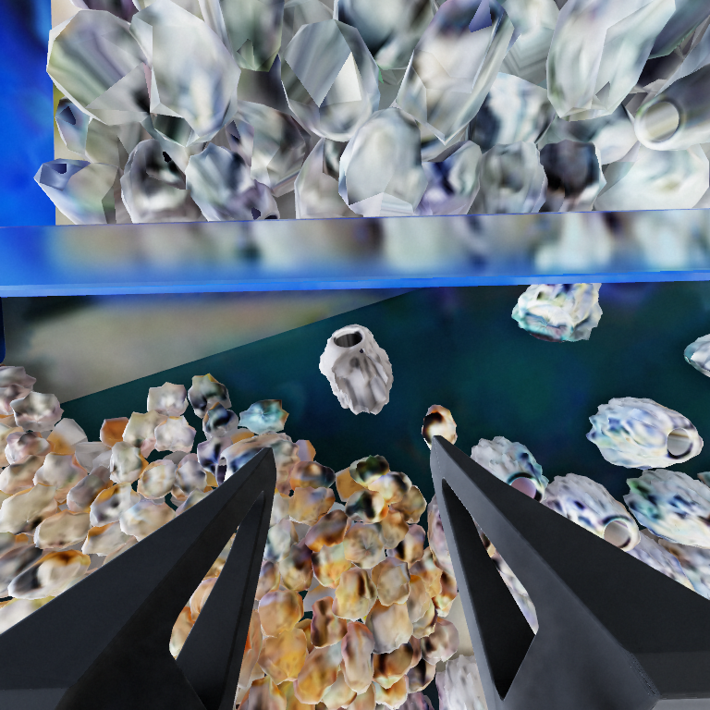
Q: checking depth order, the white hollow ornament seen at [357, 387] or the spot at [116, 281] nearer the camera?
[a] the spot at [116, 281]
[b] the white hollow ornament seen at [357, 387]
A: a
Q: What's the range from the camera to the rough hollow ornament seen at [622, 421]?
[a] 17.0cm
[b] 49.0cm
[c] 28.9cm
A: a
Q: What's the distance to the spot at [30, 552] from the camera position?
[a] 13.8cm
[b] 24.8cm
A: a
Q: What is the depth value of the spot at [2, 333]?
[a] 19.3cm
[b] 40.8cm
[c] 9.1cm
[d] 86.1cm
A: a
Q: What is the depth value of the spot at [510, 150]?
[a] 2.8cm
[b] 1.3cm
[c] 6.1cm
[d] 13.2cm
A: d
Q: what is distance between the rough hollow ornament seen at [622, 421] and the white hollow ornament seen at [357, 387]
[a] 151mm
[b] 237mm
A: a
